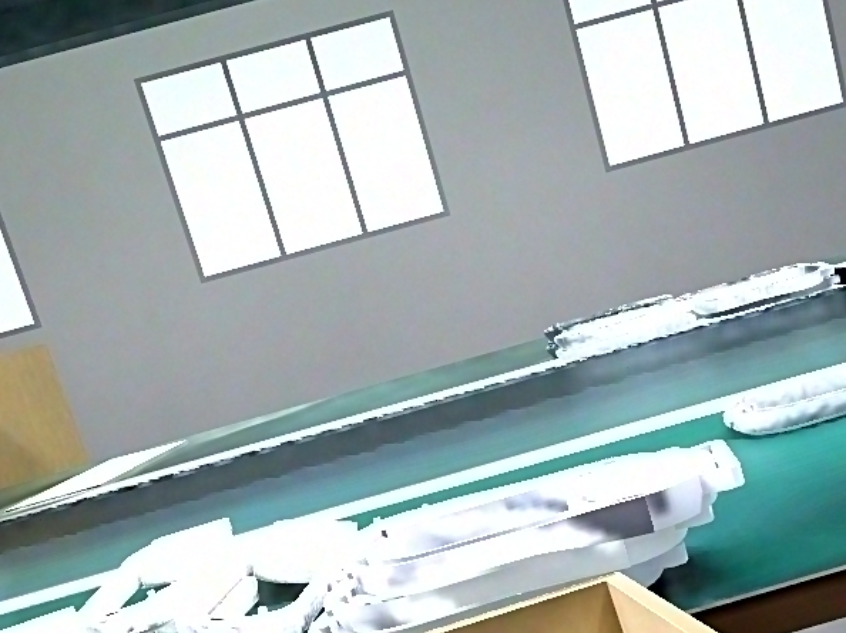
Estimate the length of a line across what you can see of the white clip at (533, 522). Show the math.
Physical size ≈ 16.6 cm
Edge pixels: (344, 571), (741, 469)
Apparent size = √((741 − 344)² + (571 − 469)²) = 410 px
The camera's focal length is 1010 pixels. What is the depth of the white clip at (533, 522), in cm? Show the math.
Distance = focal length × physical size ÷ apparent size = 1010 × 16.6 ÷ 410 = 40.9 cm
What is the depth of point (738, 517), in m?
0.488
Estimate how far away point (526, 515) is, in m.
0.453
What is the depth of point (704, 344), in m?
1.057
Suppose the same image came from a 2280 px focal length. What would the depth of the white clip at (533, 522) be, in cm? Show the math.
Distance = focal length × physical size ÷ apparent size = 2280 × 16.6 ÷ 410 = 92.3 cm
